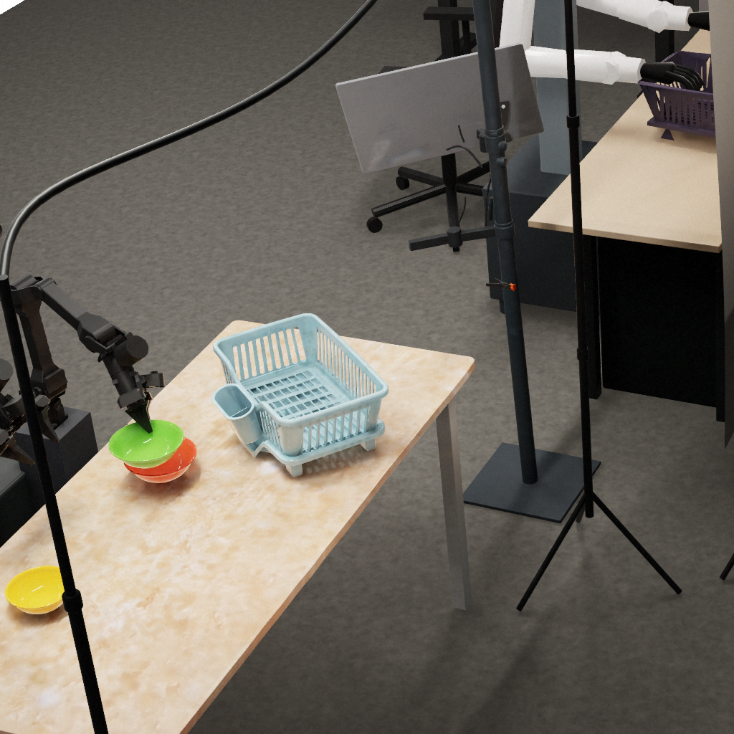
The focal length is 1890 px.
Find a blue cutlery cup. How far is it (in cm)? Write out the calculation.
Pixel: (235, 400)
Edge pixels: (222, 385), (258, 437)
Span in pixels = sqrt((258 - 222)^2 + (437 - 385)^2) = 63 px
Physical span ≈ 15.6 cm
Distance from the camera = focal length * physical span / span in pixels = 1890 * 15.6 / 63 = 468.0 cm
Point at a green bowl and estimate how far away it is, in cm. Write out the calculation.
Pixel: (137, 452)
Edge pixels: (109, 450), (183, 439)
Span in pixels = sqrt((183 - 109)^2 + (450 - 439)^2) = 75 px
Physical span ≈ 16.9 cm
Distance from the camera = focal length * physical span / span in pixels = 1890 * 16.9 / 75 = 425.9 cm
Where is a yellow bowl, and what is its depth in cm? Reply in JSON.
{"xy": [29, 592], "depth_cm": 405.6}
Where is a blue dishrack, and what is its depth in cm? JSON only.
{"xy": [323, 411], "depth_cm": 423.4}
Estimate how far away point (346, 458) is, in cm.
441.1
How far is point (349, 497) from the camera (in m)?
4.269
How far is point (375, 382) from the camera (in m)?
4.352
